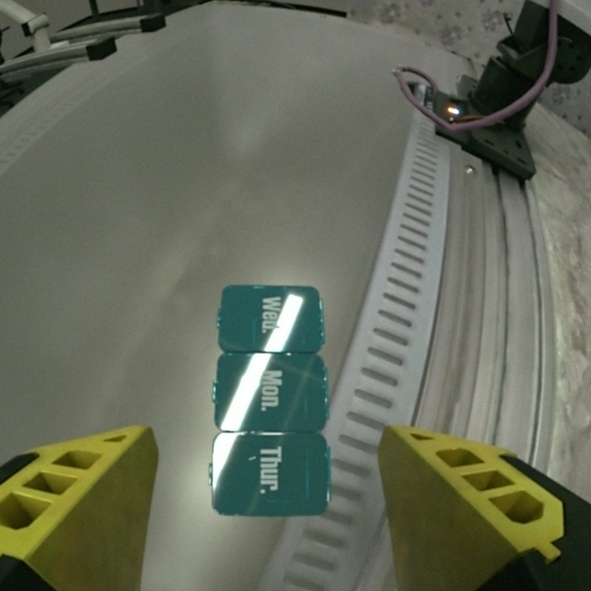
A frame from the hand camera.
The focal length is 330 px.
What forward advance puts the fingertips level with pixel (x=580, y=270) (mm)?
approx. 113 millimetres
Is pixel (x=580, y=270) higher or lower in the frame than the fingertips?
higher
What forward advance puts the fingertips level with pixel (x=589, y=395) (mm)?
approx. 36 millimetres
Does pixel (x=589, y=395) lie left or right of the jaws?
right
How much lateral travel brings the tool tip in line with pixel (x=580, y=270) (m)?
right by 0.249 metres
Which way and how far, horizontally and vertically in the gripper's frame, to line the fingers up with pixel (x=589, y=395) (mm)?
right by 204 millimetres and down by 28 millimetres
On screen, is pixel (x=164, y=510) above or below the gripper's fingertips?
below
